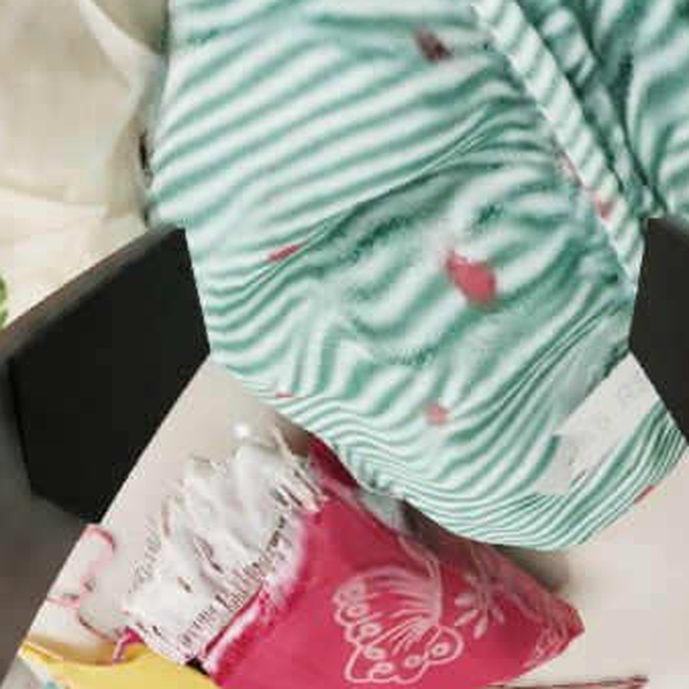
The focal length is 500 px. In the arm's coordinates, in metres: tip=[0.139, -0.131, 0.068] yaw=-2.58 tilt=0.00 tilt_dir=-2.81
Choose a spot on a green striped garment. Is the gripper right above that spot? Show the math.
Green striped garment: at (392, 270)
Where the gripper would land: (419, 238)
Offset right in the image ≈ -0.007 m
Offset up in the image ≈ -0.007 m
Image right, in the arm's axes = (cos(yaw), sin(yaw)) = (cos(-2.58), sin(-2.58)) = (-0.846, -0.533)
Image up, in the arm's axes = (-sin(yaw), cos(yaw)) = (0.533, -0.846)
Move = offset right × image right + offset up × image up = -0.007 × (-0.846, -0.533) + (-0.007) × (0.533, -0.846) = (0.002, 0.010) m
New position = tip + move = (0.139, -0.131) + (0.002, 0.010) = (0.141, -0.121) m
Distance to move = √(0.002² + 0.010²) = 0.010 m
Lined up (within 0.02 m)? 0.010 < 0.02, so yes
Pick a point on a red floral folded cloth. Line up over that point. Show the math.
Red floral folded cloth: at (406, 606)
Where the gripper would land: (419, 238)
Offset right in the image ≈ -0.009 m
Offset up in the image ≈ -0.157 m
Image right, in the arm's axes = (cos(yaw), sin(yaw)) = (cos(-2.58), sin(-2.58)) = (-0.846, -0.533)
Image up, in the arm's axes = (-sin(yaw), cos(yaw)) = (0.533, -0.846)
Move = offset right × image right + offset up × image up = -0.009 × (-0.846, -0.533) + (-0.157) × (0.533, -0.846) = (-0.076, 0.138) m
New position = tip + move = (0.139, -0.131) + (-0.076, 0.138) = (0.063, 0.007) m
Distance to move = √((-0.076)² + 0.138²) = 0.158 m
Lined up before moving (within 0.02 m)? 0.158 ≥ 0.02, so no
